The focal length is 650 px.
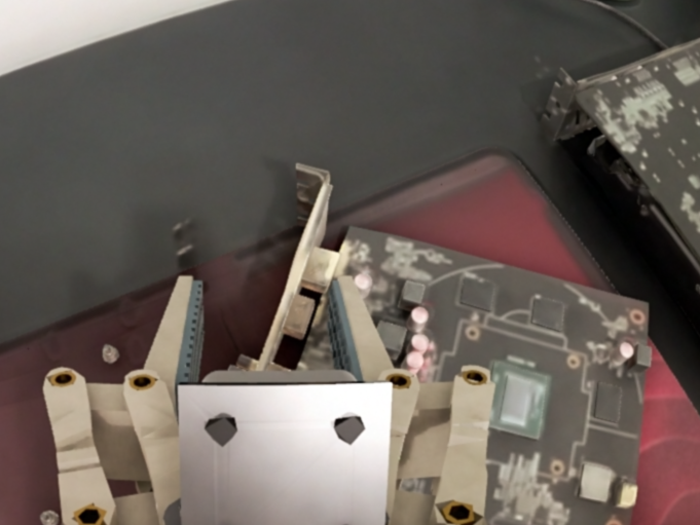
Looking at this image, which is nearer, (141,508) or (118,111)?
(141,508)

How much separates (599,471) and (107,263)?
0.21 meters

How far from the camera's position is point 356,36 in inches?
13.16

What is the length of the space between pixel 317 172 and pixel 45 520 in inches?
6.06

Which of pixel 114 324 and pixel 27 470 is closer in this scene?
pixel 27 470

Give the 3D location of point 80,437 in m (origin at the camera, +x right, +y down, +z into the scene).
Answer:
(-0.053, 0.036, 0.121)

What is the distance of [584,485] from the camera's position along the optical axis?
0.22m

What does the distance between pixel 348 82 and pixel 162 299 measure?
14.5 cm

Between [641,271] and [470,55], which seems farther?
[470,55]

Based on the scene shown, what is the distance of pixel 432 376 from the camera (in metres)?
0.24

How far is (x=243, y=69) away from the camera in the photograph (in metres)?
0.31

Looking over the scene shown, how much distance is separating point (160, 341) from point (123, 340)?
0.08 m

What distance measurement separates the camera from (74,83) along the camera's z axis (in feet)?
0.97

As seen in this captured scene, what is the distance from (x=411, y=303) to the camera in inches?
9.60

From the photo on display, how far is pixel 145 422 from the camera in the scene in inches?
5.06

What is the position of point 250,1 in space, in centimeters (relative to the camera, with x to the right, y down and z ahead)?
(-5.3, -14.5, 33.9)

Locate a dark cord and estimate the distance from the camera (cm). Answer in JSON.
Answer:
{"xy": [646, 31], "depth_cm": 36.9}

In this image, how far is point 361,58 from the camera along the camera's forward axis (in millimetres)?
326
